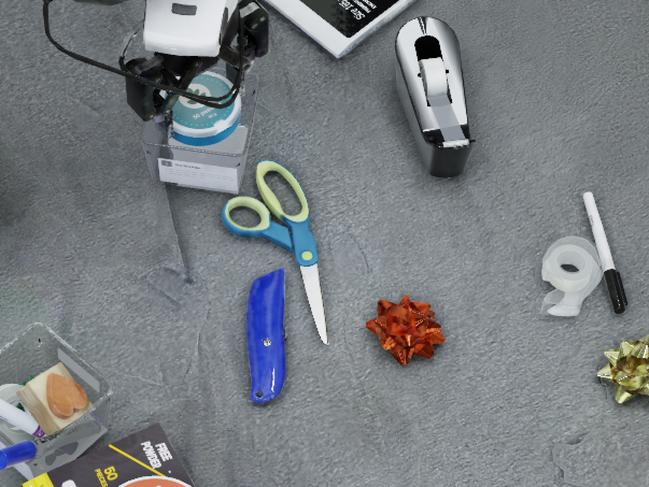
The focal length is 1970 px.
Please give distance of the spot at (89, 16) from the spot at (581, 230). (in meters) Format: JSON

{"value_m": 0.55}

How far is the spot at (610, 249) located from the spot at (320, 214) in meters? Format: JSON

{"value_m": 0.28}

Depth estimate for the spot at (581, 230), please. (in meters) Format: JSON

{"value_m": 1.89}

